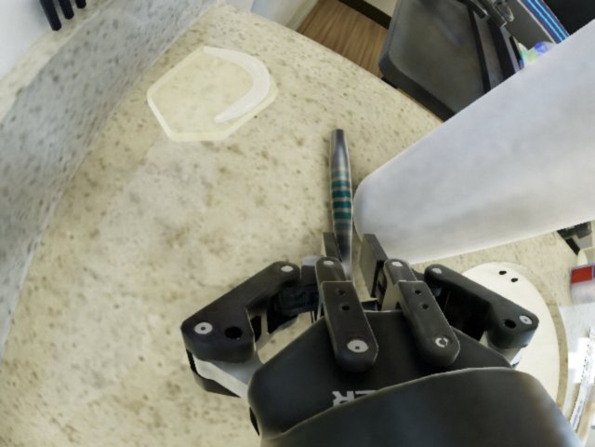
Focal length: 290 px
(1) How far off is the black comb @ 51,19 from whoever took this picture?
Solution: 2.7 inches
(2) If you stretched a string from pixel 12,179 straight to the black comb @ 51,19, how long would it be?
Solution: 2.8 inches
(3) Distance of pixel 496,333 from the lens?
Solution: 3.3 inches
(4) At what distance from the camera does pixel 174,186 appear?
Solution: 6.4 inches
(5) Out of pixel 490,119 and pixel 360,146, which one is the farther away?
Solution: pixel 360,146
